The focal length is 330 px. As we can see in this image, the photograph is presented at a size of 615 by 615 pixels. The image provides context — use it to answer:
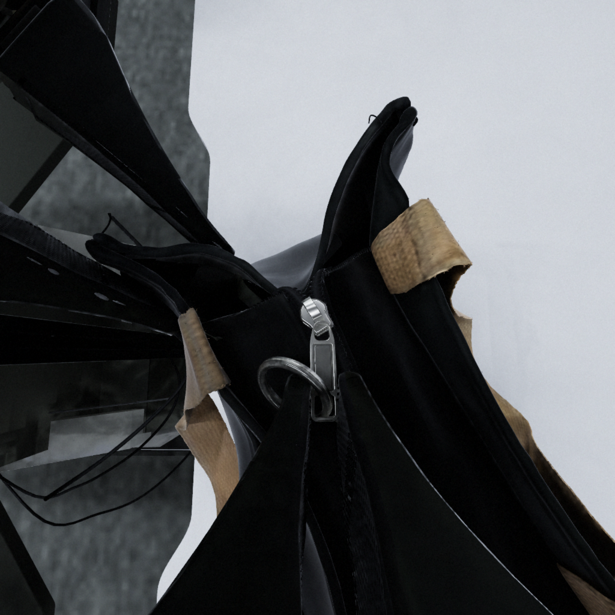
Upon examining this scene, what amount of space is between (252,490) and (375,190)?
10.1 cm

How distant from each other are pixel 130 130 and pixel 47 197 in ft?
4.428

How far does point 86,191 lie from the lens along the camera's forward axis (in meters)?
1.107

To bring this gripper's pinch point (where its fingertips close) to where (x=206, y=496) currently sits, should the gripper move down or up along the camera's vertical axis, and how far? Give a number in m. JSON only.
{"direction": "down", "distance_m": 0.128}

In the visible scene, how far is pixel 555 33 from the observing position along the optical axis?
0.321 metres

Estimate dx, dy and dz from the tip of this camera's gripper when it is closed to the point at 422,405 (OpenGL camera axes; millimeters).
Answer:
(32, -5, -9)

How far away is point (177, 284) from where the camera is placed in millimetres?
135

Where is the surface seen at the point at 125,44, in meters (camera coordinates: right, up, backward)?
(-0.648, 0.937, -1.180)

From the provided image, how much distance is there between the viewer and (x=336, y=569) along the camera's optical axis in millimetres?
108

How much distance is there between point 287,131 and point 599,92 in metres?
0.296

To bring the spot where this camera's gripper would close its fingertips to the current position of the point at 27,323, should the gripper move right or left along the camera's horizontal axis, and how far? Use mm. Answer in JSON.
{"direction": "left", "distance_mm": 242}

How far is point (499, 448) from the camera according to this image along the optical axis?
0.108 meters

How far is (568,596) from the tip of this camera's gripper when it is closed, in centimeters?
10.4

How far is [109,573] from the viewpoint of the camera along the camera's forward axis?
3.109 ft

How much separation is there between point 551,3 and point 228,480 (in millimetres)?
517

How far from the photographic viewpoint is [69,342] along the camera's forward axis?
0.346 meters

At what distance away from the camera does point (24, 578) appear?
25.2cm

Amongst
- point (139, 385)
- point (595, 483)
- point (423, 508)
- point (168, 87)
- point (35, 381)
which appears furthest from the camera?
point (168, 87)

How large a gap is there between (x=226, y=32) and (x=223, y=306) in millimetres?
275

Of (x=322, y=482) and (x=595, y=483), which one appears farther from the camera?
(x=595, y=483)

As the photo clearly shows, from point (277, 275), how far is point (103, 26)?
0.333 meters

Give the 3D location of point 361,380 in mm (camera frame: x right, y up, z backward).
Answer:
(14, -19, -87)

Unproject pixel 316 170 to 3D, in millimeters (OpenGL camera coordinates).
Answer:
(9, 127, -307)

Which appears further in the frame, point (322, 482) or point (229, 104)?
point (229, 104)

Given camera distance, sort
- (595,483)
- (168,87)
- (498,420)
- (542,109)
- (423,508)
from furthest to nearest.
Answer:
(168,87)
(542,109)
(595,483)
(498,420)
(423,508)

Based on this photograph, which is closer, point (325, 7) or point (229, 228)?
point (229, 228)

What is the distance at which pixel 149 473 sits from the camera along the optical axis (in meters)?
0.982
